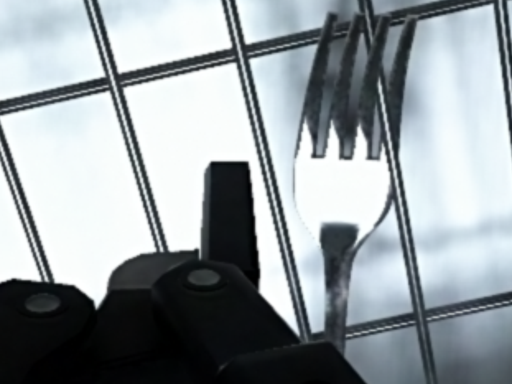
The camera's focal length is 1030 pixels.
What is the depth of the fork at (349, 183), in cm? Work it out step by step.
Actual span ≈ 2.2 cm
Endpoints: (293, 183), (391, 183)
Span in the image = 391 - 293 = 98 px
Depth = focal length · actual span / span in the image = 1030 · 2.2 / 98 = 23.1 cm
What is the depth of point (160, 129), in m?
0.249
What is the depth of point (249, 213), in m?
0.143
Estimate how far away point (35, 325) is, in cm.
11.0
